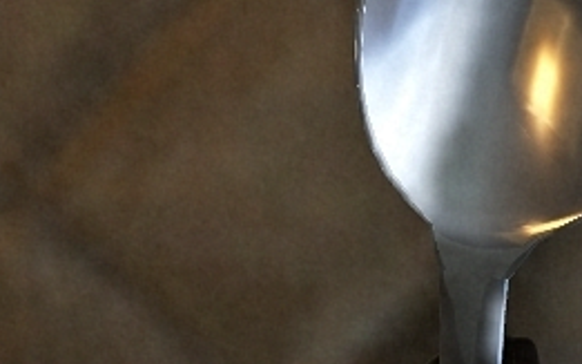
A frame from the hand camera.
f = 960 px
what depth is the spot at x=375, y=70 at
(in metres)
roughly 0.090 m
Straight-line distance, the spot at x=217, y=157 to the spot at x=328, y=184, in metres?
roughly 0.014 m
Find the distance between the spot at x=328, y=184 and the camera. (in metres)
roughly 0.121 m
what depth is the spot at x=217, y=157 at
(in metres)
roughly 0.121 m
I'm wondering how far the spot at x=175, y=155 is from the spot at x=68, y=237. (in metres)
roughly 0.020 m
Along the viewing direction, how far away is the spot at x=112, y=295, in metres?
roughly 0.133 m
